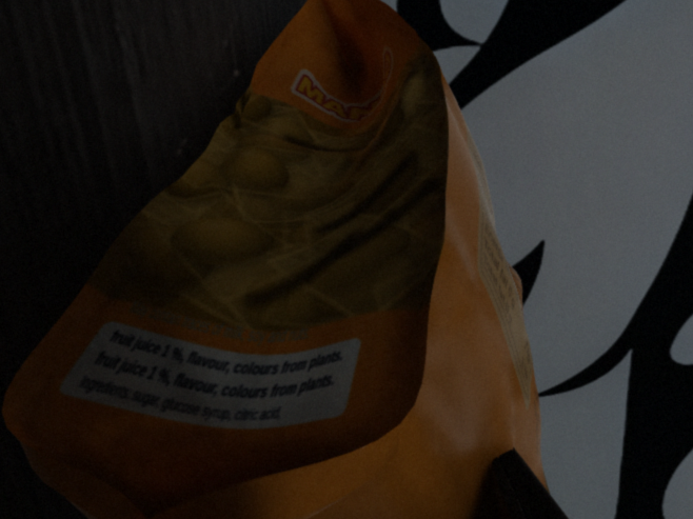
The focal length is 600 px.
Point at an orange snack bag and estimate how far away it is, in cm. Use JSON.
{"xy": [364, 294], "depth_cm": 8.1}
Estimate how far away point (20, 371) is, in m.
0.072
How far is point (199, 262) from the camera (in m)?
0.091
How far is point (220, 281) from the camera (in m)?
0.089
